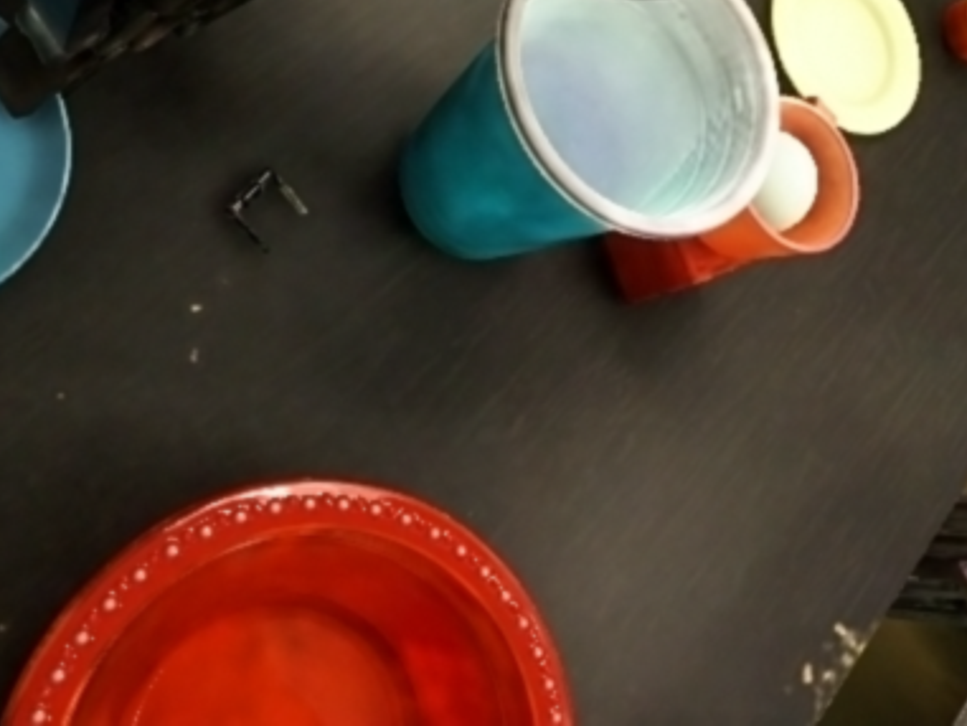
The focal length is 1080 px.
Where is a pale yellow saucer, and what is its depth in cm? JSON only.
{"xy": [826, 13], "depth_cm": 53.7}
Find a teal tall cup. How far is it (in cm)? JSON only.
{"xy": [704, 90], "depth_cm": 36.2}
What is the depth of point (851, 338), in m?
0.504
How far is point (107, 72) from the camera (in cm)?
37.5
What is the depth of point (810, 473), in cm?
47.7
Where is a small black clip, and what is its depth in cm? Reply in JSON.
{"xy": [260, 184], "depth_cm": 38.3}
